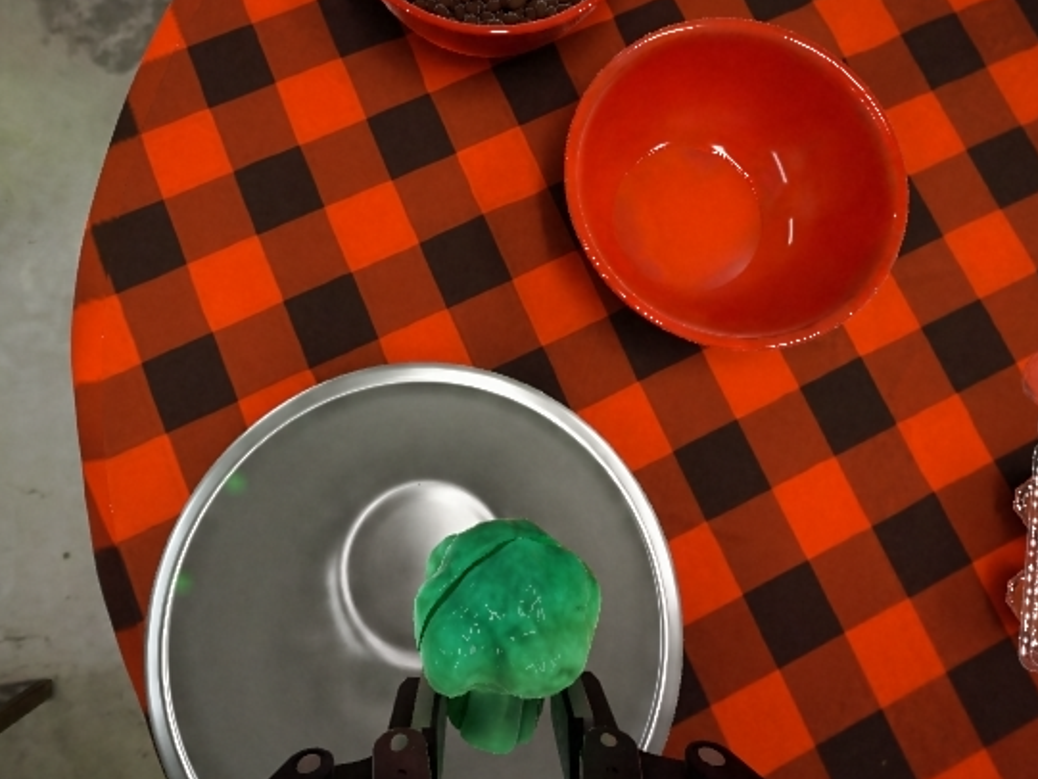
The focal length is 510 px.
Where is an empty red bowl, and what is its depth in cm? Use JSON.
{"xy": [739, 185], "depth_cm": 29.4}
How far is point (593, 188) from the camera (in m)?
0.280
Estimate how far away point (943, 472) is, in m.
0.279
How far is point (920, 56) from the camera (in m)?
0.311
